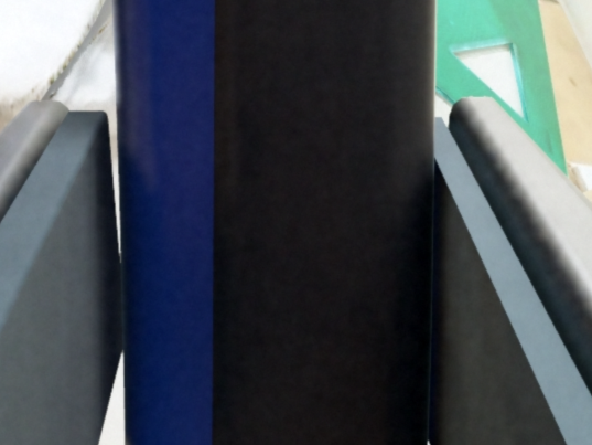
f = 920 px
The spot at (x=409, y=115) — depth?
about 2.4 inches

quick q: the spot at (x=33, y=166) under 2 inches from the cam? (Y/N)
N

Guess how far the spot at (x=395, y=162) is from the lens.
about 2.4 inches

